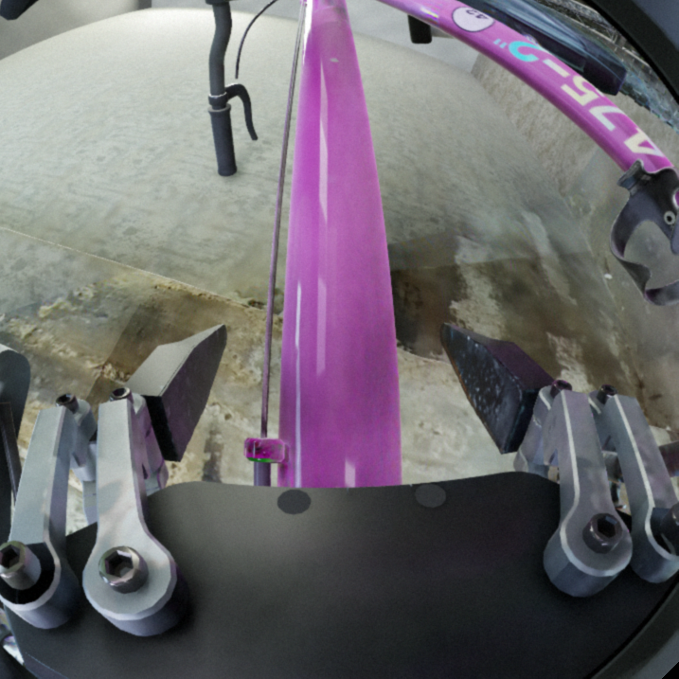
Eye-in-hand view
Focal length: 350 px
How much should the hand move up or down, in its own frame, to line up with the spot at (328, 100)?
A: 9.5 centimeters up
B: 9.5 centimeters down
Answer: A
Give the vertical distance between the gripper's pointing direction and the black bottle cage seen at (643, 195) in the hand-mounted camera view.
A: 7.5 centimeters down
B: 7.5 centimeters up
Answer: B
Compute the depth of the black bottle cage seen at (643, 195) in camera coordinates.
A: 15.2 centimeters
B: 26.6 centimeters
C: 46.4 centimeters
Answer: A
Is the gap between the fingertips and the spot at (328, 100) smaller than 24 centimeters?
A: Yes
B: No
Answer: A
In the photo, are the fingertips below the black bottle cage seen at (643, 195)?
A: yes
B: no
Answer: A
